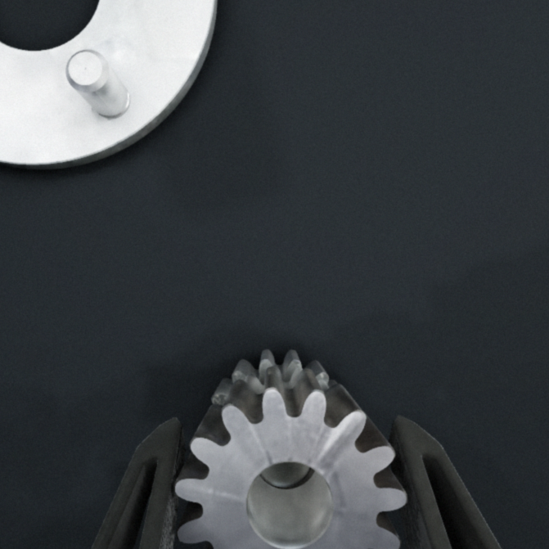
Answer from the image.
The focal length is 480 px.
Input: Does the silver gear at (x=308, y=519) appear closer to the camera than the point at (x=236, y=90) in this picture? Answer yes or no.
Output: Yes
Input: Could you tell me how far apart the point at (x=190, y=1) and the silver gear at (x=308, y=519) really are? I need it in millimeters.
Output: roughly 180 millimetres
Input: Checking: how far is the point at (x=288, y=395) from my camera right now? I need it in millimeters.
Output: The depth is 105 millimetres.
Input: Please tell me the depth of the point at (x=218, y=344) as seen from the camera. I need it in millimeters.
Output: It's roughly 186 millimetres from the lens.
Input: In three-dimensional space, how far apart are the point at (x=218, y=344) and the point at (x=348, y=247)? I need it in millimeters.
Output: I'd say 63 millimetres.
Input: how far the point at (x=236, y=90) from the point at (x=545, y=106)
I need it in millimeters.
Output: Close to 121 millimetres.
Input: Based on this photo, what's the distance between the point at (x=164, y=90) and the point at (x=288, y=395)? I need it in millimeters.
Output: It's about 131 millimetres.
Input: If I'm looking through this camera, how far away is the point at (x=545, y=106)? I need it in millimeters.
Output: It's 191 millimetres away.
